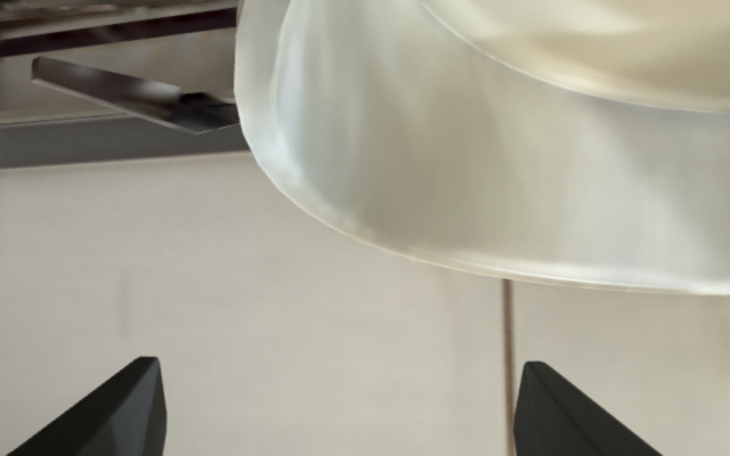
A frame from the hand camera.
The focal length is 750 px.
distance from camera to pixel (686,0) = 18.7 cm
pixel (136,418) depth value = 9.9 cm
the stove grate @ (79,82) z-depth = 29.6 cm
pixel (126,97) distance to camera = 31.3 cm
